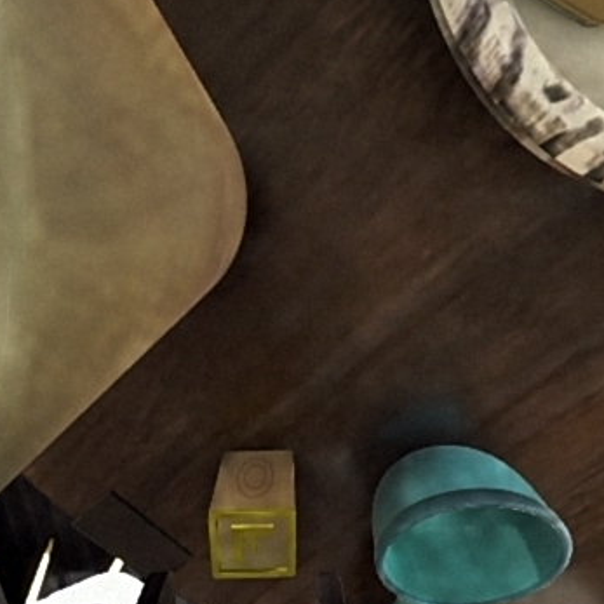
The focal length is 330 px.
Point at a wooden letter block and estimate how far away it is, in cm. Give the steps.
Location: (258, 502)
Endpoints: (207, 515), (295, 515)
Size in the image = 295 - 207 = 88 px
Actual size ≈ 2.9 cm
Distance = focal length × actual size / size in the image = 330 × 2.9 / 88 = 10.9 cm
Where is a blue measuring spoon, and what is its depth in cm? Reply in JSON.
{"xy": [505, 545], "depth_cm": 12.8}
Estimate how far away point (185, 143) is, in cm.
3.8
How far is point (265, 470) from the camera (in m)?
0.126
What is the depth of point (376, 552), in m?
0.111
